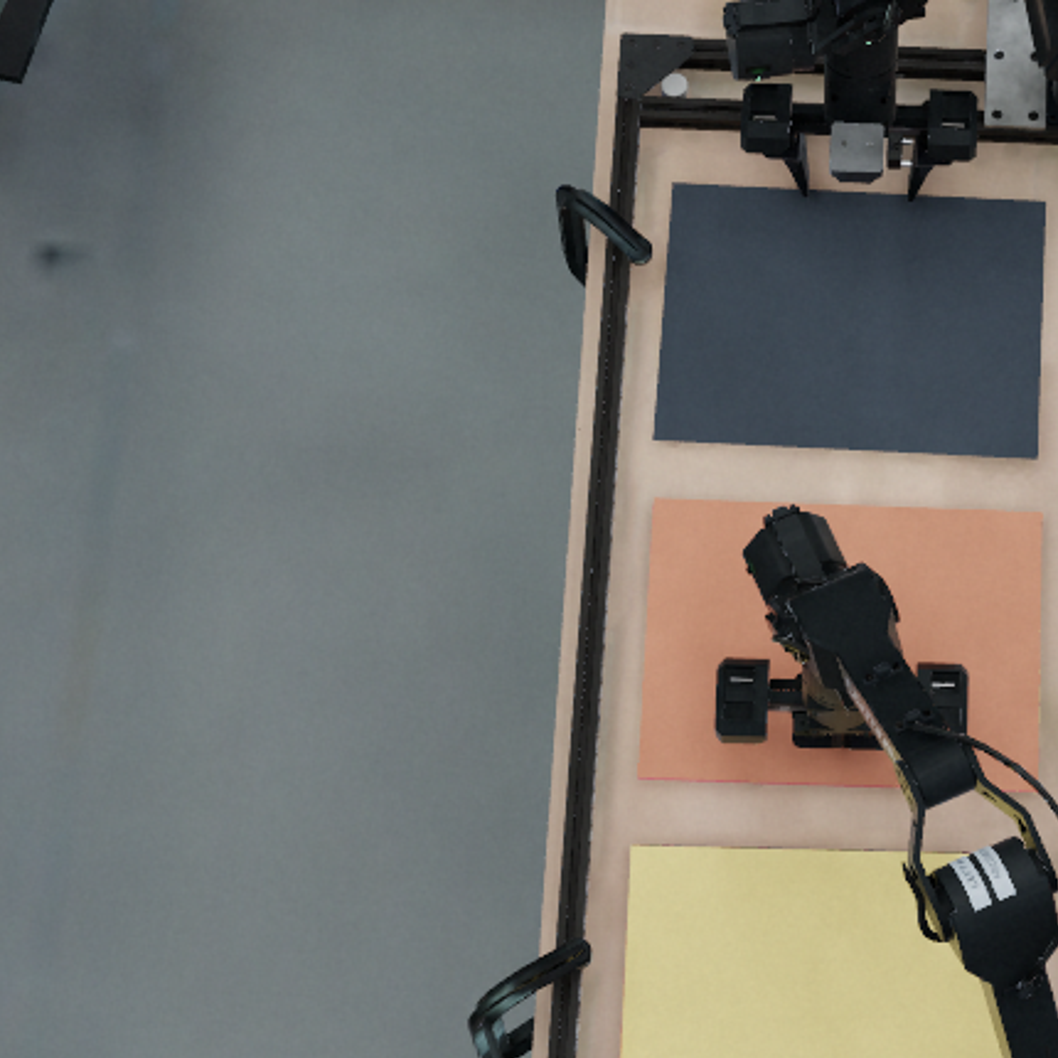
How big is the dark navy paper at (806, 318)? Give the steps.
True size: about 30.3 cm
Edges: (662, 311), (1040, 330)
Size in pixels = sqrt((1040 - 662)^2 + (330 - 311)^2) = 378 px
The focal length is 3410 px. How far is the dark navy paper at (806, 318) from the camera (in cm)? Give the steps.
Distance = focal length * true size / size in pixels = 3410 * 30.3 / 378 = 273.3 cm
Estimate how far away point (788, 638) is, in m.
2.357
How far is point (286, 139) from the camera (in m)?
3.673
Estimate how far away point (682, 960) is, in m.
2.538
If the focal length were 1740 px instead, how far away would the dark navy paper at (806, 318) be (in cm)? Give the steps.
Distance = focal length * true size / size in pixels = 1740 * 30.3 / 378 = 139.5 cm
